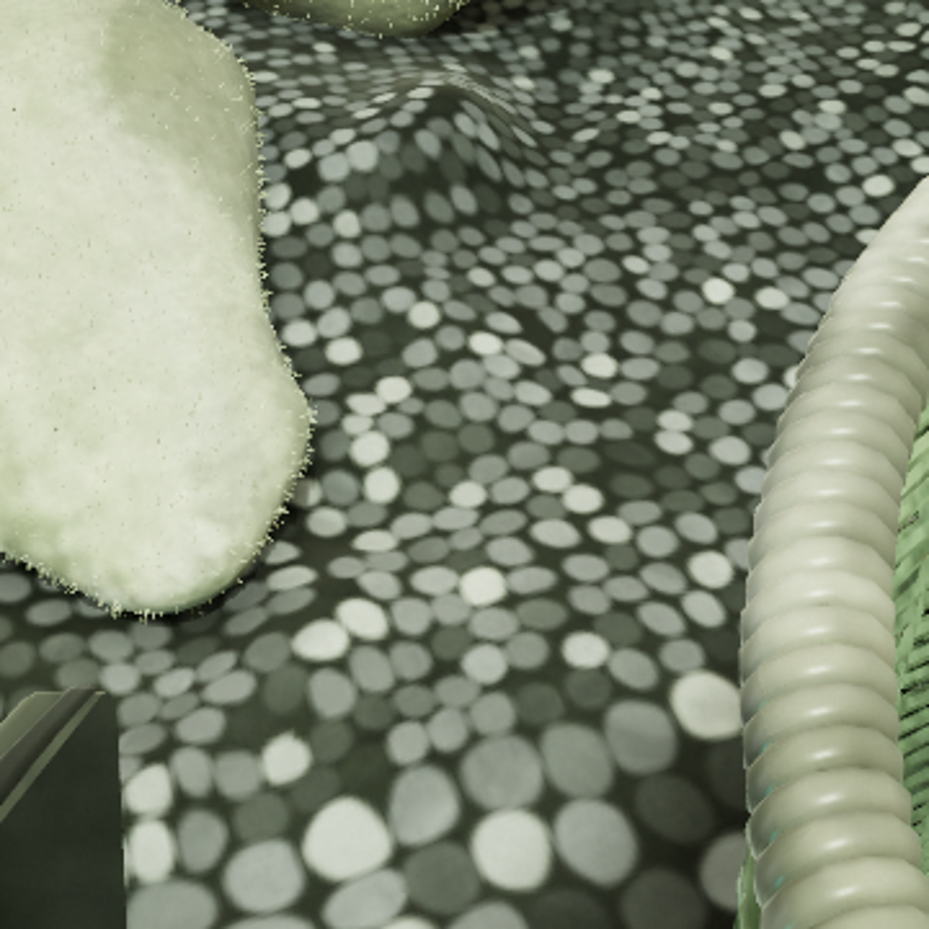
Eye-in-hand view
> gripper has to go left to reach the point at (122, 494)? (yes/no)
Yes.
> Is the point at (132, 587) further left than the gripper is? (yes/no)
Yes.
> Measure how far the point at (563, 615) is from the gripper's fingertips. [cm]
The gap is 33.0 cm.
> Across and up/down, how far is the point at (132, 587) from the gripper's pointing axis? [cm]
To center the point at (132, 587) on the tool axis, the gripper moves 11.3 cm to the left and 6.2 cm down.
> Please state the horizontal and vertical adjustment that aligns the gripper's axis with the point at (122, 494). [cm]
It's 11.7 cm to the left and 3.7 cm down in the gripper's frame.
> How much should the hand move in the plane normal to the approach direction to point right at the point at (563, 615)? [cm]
To center the point at (563, 615) on the tool axis, the gripper moves 0.7 cm to the right and 7.1 cm down.
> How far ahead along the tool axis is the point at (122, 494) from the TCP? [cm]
Still 32.7 cm.
